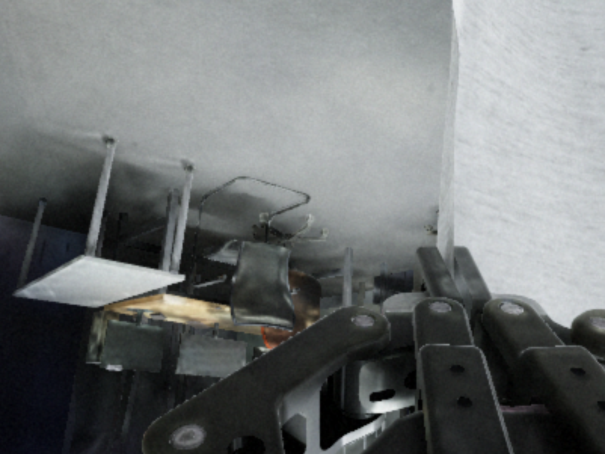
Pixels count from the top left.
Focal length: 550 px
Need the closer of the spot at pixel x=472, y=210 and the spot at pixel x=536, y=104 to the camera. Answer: The spot at pixel x=472, y=210.
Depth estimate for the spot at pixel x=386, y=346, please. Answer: 12.2 cm.
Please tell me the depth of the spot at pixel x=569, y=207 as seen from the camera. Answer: 22.7 cm.
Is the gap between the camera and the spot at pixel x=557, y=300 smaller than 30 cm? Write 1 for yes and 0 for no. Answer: 1
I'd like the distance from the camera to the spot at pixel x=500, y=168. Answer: 21.1 cm.
